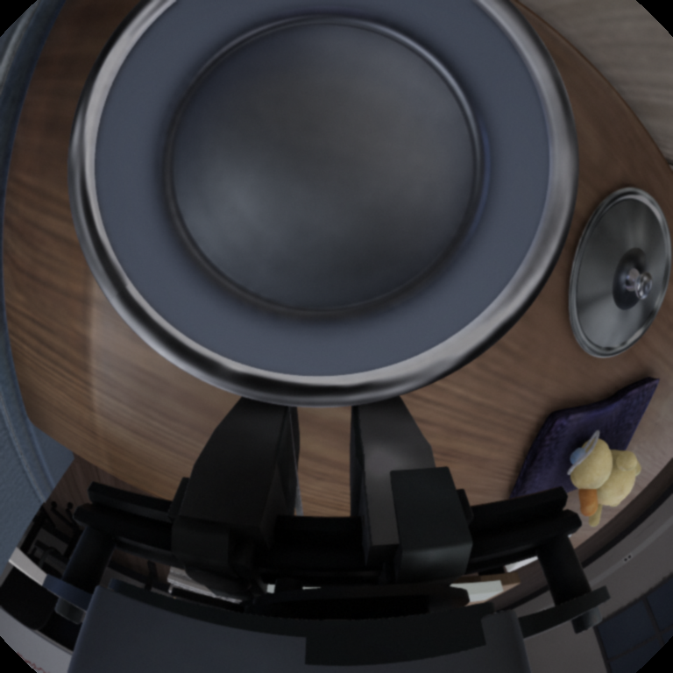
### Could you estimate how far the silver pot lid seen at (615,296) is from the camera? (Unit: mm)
107mm.

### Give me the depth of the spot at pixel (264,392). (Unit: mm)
61mm.

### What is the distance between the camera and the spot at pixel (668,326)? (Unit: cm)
11.9cm.

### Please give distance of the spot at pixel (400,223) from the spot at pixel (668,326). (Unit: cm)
20.5cm.

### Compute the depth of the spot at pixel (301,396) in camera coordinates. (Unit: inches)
2.4in.

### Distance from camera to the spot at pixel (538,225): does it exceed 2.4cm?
Yes.

